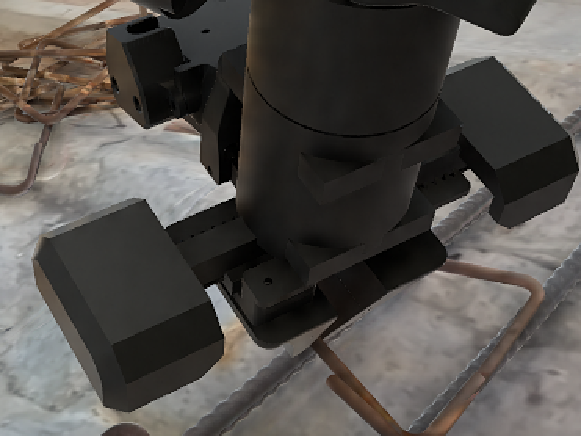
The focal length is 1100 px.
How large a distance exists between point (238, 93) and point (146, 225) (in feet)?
0.169

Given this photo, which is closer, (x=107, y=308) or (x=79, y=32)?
(x=107, y=308)

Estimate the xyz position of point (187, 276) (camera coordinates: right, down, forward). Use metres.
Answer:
(-0.032, 0.018, 0.335)

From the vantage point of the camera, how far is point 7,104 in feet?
2.407

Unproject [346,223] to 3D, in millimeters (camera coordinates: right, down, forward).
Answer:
(17, 2, 332)

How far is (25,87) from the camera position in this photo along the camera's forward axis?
731 millimetres

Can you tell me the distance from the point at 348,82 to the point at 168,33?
0.308 feet

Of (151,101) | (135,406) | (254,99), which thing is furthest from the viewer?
(151,101)

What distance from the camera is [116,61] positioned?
1.191 ft

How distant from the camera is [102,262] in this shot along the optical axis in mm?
336

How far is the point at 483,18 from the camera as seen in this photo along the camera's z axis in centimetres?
26.0

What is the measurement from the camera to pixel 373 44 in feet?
0.899

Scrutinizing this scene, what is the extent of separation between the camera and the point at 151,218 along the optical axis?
0.347m

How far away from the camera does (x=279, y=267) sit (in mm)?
356

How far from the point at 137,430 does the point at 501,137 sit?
6.96 inches

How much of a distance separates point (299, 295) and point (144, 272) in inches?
2.21

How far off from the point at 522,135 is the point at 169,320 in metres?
0.142

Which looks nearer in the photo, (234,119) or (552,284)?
(234,119)

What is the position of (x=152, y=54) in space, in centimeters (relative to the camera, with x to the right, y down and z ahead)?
(-4.4, -5.3, 35.5)

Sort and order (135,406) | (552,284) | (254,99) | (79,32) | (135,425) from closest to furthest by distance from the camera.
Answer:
(254,99)
(135,406)
(135,425)
(552,284)
(79,32)

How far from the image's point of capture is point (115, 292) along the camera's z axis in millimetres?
330

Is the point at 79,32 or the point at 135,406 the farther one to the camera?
the point at 79,32

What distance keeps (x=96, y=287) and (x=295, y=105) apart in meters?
0.085
